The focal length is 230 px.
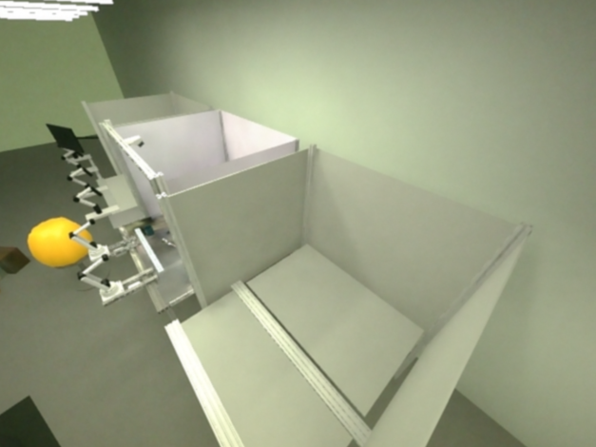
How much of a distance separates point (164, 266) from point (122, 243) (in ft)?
1.89

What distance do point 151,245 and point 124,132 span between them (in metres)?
1.04

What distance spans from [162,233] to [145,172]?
126.3 cm

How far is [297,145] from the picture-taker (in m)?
1.77

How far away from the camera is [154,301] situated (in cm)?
165.1

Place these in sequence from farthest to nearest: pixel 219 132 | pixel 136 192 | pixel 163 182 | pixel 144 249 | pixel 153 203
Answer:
pixel 219 132 > pixel 153 203 > pixel 136 192 > pixel 144 249 > pixel 163 182

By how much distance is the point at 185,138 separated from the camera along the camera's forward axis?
231.5cm

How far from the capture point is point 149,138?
6.827 ft

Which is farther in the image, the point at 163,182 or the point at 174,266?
the point at 174,266

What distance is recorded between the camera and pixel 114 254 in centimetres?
195.0

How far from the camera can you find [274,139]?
1969 millimetres

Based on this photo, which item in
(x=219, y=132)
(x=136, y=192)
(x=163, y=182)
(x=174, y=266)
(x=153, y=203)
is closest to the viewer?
(x=163, y=182)

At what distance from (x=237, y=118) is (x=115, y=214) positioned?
68.02 inches

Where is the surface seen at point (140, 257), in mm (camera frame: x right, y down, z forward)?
(-1426, 304, 1963)

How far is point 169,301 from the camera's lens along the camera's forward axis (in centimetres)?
164.8

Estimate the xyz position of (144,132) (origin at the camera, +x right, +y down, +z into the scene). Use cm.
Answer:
(-143.2, -84.5, 202.7)

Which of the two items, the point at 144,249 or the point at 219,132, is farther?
the point at 219,132

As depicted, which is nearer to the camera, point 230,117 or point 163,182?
point 163,182

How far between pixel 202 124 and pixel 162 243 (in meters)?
1.32

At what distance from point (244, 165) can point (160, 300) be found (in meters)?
1.20

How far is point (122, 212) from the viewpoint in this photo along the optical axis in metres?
2.45

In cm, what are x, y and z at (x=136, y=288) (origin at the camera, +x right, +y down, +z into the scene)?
(-125.5, 50.5, 168.4)

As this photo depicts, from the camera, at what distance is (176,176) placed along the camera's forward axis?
95.65 inches
